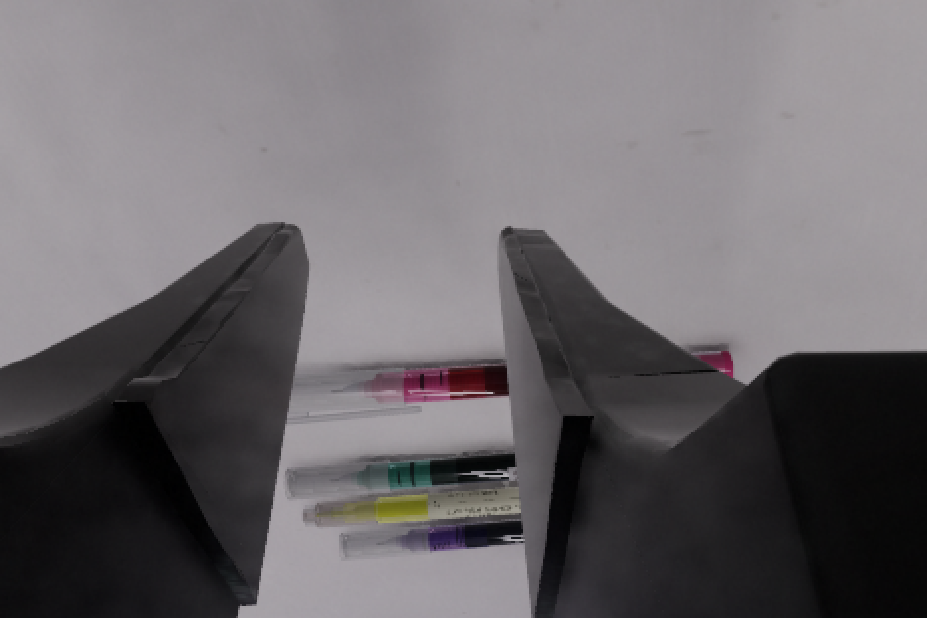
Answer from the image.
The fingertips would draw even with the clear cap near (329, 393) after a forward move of 54 mm.
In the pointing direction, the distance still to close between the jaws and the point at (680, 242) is 66 mm.
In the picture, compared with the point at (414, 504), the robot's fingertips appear higher.
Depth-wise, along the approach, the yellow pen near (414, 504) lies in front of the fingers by 57 mm.
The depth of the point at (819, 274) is 282 mm.
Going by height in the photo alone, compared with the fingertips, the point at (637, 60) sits higher.
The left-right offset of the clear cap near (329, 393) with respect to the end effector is 29 mm left.
